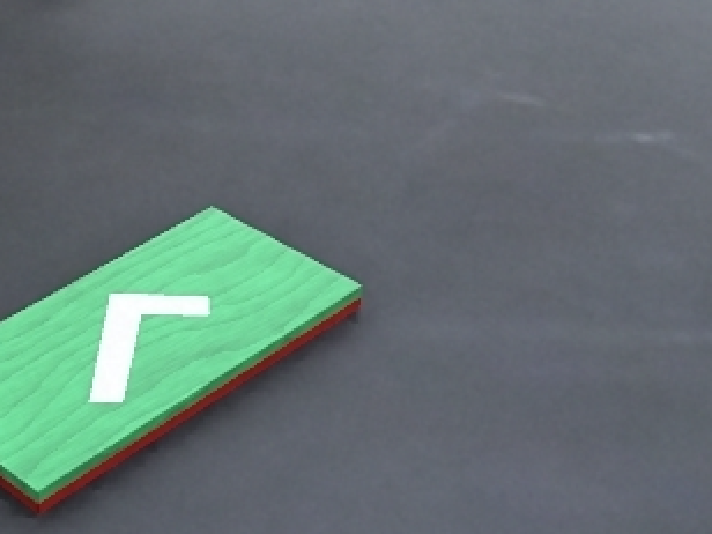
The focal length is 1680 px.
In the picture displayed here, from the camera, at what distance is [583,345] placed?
0.316 meters

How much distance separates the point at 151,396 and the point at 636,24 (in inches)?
7.61

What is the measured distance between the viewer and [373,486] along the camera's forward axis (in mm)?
281

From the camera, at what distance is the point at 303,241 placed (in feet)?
1.116

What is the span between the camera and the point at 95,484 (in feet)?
0.910

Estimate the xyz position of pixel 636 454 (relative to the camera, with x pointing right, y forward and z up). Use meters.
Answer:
(0.047, 0.291, -0.032)

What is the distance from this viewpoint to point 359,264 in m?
0.334

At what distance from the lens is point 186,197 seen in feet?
1.155

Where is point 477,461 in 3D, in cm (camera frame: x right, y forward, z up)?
(2.0, 28.7, -3.3)

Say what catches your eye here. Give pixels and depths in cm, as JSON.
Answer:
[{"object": "green rectangular tile", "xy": [204, 278], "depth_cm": 31.8}]

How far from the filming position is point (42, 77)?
39.4cm

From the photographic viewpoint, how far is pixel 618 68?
408 mm
